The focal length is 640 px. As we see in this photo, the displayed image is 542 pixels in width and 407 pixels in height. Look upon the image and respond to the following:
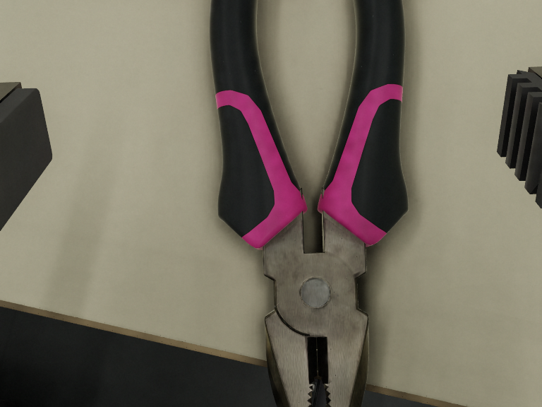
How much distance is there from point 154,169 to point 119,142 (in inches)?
0.51

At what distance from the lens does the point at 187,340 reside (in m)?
0.18

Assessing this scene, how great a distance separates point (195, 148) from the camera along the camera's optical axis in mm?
185

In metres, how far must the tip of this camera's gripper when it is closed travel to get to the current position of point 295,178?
0.07

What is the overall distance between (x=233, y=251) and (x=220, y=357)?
0.74 m

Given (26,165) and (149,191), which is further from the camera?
(149,191)

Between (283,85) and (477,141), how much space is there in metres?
0.06

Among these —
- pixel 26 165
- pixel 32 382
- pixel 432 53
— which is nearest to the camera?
pixel 26 165

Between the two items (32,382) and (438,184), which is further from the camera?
(32,382)

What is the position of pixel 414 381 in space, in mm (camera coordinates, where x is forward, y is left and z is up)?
(176, -39, -48)

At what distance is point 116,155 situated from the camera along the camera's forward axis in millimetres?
185

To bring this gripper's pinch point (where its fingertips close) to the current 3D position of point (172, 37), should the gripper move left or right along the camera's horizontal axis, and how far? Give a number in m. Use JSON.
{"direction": "left", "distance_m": 0.029}

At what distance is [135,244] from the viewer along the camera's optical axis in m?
0.18

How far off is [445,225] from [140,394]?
0.79m

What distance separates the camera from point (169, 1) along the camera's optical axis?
0.19 meters

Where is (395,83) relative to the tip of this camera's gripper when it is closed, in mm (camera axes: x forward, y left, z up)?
(72, -32, 18)

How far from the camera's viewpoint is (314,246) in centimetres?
18.0

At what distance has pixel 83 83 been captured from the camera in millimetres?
188

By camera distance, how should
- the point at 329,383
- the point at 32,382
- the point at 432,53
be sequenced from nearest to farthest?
the point at 329,383 → the point at 432,53 → the point at 32,382

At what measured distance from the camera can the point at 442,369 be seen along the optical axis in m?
0.18

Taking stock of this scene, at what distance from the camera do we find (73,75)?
0.19 meters

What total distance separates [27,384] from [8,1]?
0.82m

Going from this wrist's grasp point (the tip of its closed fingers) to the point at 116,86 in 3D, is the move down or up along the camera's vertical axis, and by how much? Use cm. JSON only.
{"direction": "up", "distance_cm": 2.1}

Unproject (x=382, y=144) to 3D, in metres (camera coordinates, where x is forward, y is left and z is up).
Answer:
(0.166, -0.029, 0.015)

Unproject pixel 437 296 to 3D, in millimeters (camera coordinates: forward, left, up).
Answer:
(178, -46, -26)

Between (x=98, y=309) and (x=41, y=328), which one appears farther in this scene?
(x=41, y=328)

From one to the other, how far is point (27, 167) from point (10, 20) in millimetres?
121
